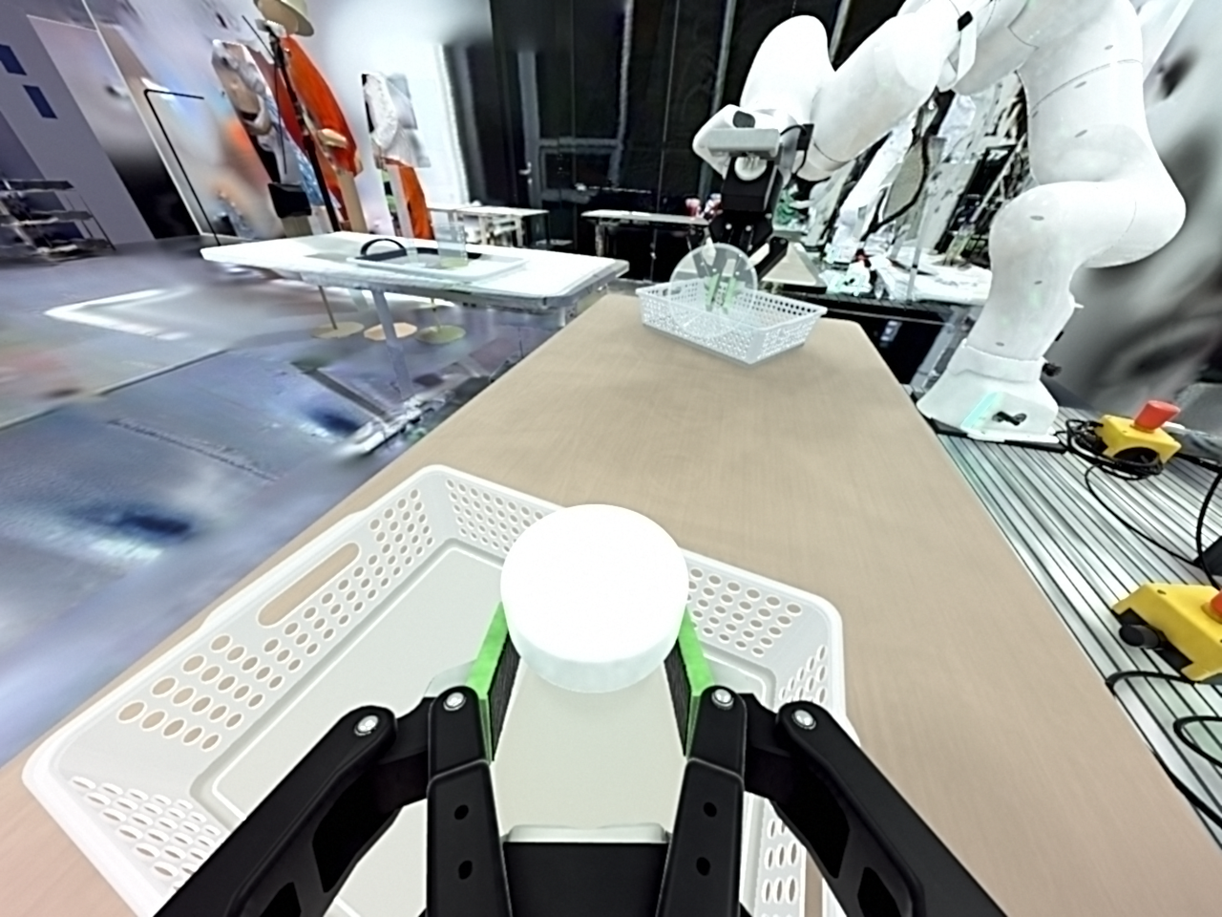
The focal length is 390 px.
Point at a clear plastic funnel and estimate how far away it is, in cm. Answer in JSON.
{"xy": [698, 316], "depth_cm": 49.0}
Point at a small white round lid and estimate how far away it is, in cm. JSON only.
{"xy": [600, 589], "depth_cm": 10.9}
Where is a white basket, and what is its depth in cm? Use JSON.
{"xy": [426, 607], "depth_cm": 28.8}
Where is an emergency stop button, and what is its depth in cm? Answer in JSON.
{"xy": [1176, 613], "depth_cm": 39.2}
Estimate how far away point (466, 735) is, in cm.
9.0
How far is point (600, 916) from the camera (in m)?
0.063
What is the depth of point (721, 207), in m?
0.501
